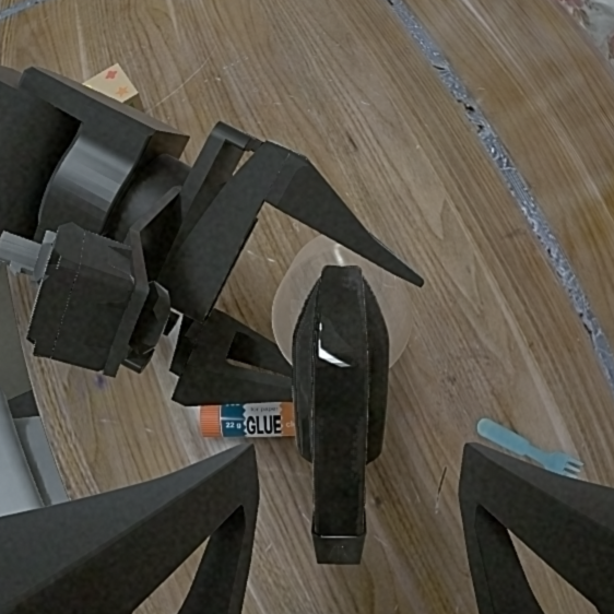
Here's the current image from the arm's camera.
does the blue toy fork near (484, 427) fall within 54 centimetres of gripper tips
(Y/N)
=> Y.
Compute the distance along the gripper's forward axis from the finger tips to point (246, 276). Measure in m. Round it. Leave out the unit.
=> 0.27
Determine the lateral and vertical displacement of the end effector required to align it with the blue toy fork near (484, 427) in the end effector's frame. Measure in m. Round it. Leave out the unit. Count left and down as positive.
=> -0.10, 0.13
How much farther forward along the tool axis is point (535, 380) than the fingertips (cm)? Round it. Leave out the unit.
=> 26
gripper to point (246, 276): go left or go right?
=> left
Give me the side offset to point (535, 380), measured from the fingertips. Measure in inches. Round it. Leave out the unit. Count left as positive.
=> -6
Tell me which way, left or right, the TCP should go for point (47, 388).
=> left
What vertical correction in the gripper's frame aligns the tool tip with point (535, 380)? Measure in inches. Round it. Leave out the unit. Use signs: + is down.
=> 4
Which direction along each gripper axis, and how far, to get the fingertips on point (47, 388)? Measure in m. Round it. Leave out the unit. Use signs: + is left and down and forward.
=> 0.24, 0.09, 0.20
